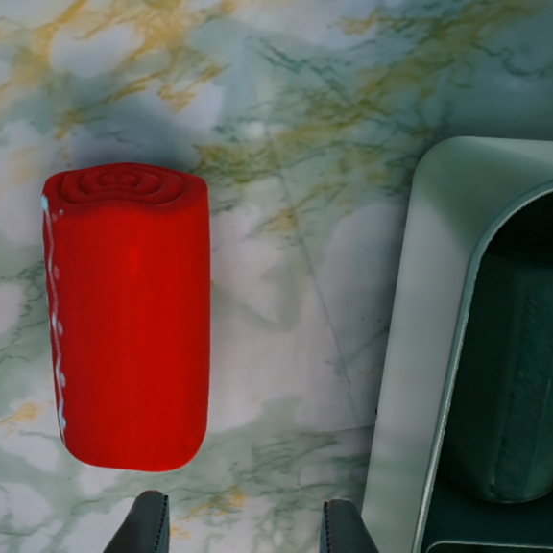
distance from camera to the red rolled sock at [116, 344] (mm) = 171
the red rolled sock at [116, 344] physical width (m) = 0.050
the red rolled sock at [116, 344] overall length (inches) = 3.8
